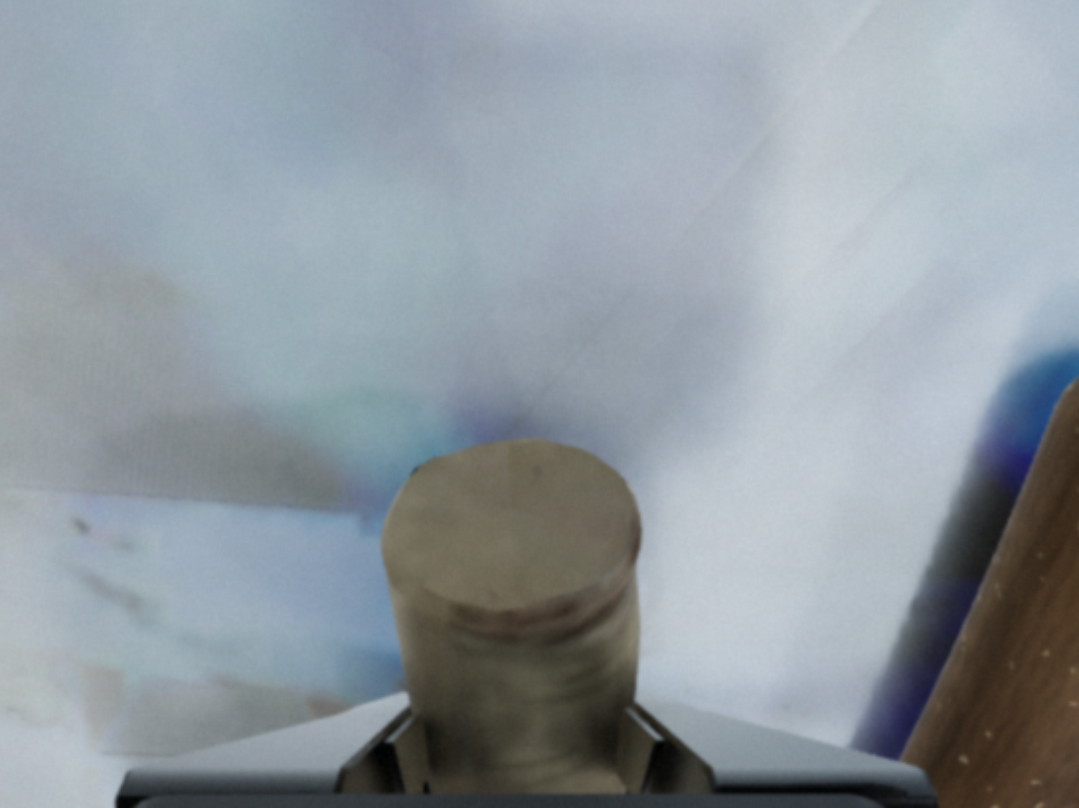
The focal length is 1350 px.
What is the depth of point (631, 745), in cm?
15.7
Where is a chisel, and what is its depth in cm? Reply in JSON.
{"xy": [469, 530], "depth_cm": 15.3}
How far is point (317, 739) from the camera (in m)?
0.144
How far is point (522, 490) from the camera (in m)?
0.157
